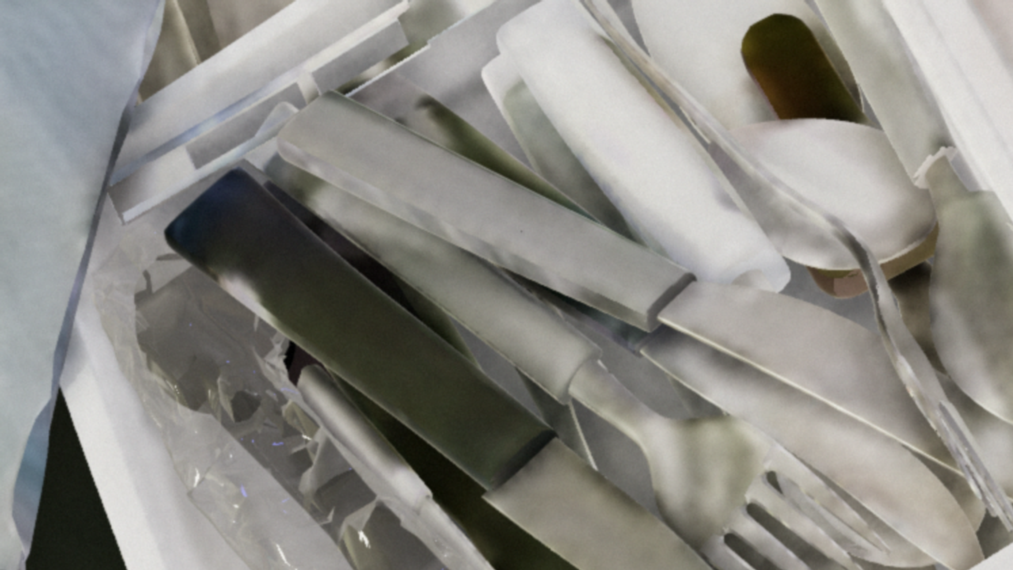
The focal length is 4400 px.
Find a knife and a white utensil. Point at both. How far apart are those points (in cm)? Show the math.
Knife: pixel (280, 253), depth ≈ 90.9 cm
White utensil: pixel (605, 101), depth ≈ 90.4 cm
Gap in the image plane ≈ 7.4 cm
Depth gap = 90.9 - 90.4 = 0.5 cm
Straight-line distance = sqrt(gap in the image plane^2 + depth gap^2) = sqrt(7.4^2 + 0.5^2) = 7.4 cm
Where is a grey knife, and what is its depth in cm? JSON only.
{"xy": [463, 204], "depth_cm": 88.9}
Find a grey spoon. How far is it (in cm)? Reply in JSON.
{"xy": [975, 338], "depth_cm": 83.5}
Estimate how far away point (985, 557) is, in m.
0.83
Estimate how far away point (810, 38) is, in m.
0.91
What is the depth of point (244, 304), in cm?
91.3
